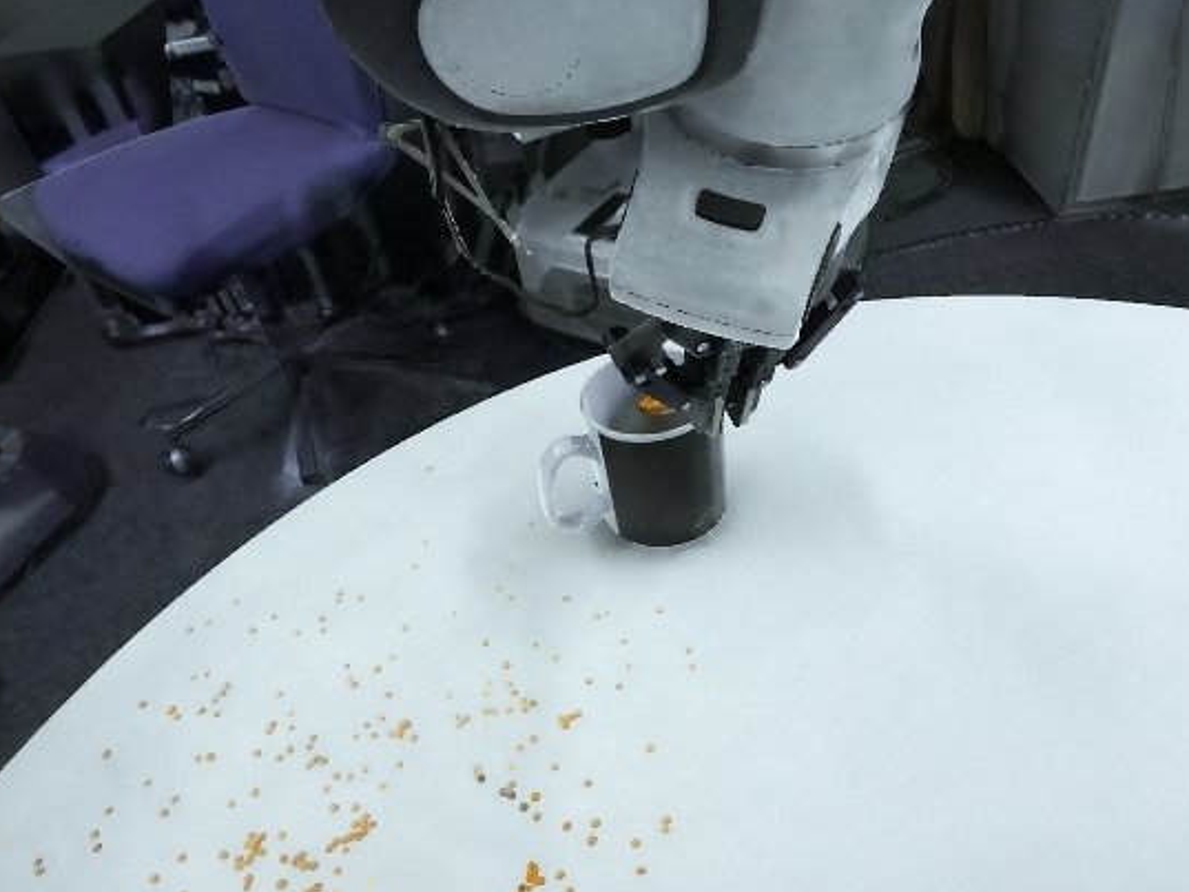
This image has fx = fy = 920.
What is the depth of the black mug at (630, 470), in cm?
61.7
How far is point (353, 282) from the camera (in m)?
2.228
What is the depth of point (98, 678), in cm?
57.8
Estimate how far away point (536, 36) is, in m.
0.222
